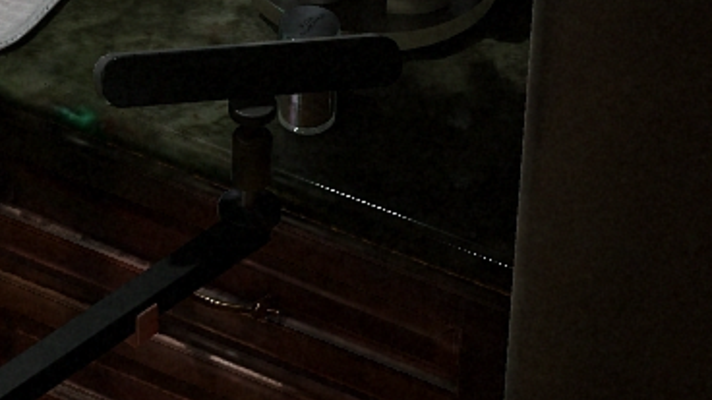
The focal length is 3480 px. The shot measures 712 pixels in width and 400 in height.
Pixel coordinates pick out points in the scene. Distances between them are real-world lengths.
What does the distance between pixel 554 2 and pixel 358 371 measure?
590mm

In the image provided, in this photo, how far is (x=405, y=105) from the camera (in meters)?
2.522

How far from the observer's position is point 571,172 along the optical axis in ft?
6.871

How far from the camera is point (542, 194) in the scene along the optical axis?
6.943 ft

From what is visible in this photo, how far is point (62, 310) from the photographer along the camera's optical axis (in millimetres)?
2674

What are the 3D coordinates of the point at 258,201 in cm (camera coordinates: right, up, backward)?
(-5.7, -0.1, -204.6)

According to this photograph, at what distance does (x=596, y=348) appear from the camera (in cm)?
217.0

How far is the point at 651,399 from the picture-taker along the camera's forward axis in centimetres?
217.3

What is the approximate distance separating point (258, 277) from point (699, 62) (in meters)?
0.627

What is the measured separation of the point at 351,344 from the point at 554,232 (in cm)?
44.3

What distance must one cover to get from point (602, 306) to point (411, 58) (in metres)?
0.464

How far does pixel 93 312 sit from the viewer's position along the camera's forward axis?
1978 millimetres

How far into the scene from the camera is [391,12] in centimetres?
256.0

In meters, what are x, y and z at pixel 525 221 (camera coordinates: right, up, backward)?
(0.104, -0.013, -2.137)

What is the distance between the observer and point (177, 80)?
6.483 ft

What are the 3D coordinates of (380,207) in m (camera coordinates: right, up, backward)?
(0.017, -0.005, -2.438)

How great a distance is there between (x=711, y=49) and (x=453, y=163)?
50.9 centimetres
